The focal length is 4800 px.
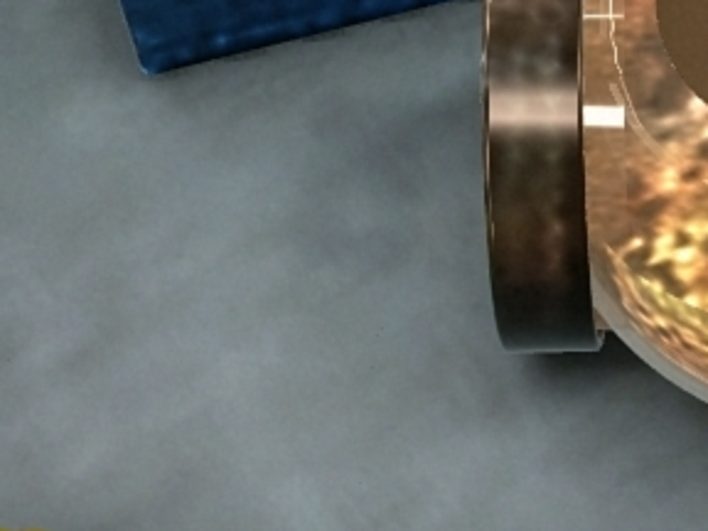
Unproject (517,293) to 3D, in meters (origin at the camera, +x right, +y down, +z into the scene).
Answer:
(0.025, 0.004, 0.726)

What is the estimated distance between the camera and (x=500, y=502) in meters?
0.753

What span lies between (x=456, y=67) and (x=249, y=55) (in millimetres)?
35

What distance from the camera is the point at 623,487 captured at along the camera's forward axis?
75.1 centimetres

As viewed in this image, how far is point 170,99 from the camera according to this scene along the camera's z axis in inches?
31.57

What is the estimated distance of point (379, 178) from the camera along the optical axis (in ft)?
2.584

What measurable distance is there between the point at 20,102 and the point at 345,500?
3.84 inches

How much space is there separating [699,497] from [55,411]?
0.347ft

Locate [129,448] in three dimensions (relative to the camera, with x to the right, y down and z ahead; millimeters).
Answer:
(-36, 29, 768)

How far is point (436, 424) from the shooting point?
30.00 inches

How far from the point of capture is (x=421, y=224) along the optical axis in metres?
0.782

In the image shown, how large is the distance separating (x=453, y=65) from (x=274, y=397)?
6.8cm

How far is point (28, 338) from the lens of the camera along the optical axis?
2.563ft

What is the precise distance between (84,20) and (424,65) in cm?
6.0

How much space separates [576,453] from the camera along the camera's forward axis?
2.479 ft

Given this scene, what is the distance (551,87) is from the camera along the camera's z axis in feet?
2.349

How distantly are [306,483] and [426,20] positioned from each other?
8.9cm

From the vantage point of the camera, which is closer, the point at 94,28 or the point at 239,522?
the point at 239,522

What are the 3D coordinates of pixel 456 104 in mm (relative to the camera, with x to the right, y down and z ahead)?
(17, -27, 793)
